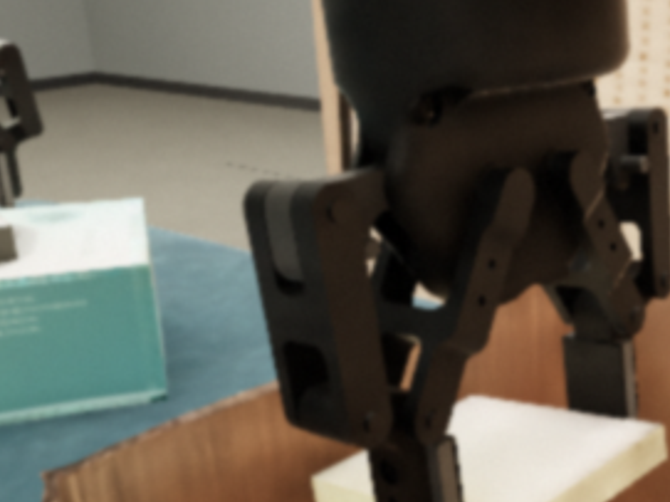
Q1. Estimate how far the spot at pixel column 493, row 139 lies from the spot at pixel column 203, row 416 in the physical scene. (in cm) Digits only.
A1. 11.1

Q2. Which has more distance from the camera: the spot at pixel column 203, row 416 or the spot at pixel column 344, row 236?
A2. spot at pixel column 203, row 416

Q3. Please identify which of the spot at pixel column 658, row 85 and the spot at pixel column 278, row 320 is nearest the camera.
A3. spot at pixel column 278, row 320

Q4. If I'm looking through this camera, how far away is the spot at pixel column 396, row 139? (in cm) Digits only.
A4. 21.3

Q5. What is the distance between the camera and the spot at pixel column 653, row 367? (in cm) Digits only.
A5. 35.0

Q6. Give me the range from the camera to the spot at pixel column 493, row 139. (in cm) Digits only.
A6. 22.7

Q7. Checking: how far is the spot at pixel column 278, row 320 from the spot at pixel column 344, row 236? (in cm) Digits only.
A7. 2.7

